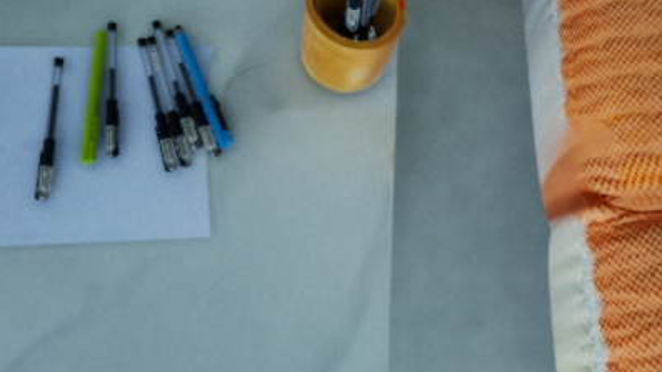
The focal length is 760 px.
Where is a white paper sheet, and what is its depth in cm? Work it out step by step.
Position in the image: (4, 147)
Edges: (38, 46), (47, 243)
Apparent size = sqrt((47 - 38)**2 + (243 - 46)**2) = 197 px
Actual size ~ 20.7 cm
Distance from the camera = focal length * actual size / apparent size = 760 * 20.7 / 197 = 79.9 cm
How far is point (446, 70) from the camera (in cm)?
137.6
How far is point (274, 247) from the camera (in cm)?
76.0
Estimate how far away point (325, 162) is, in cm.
79.6
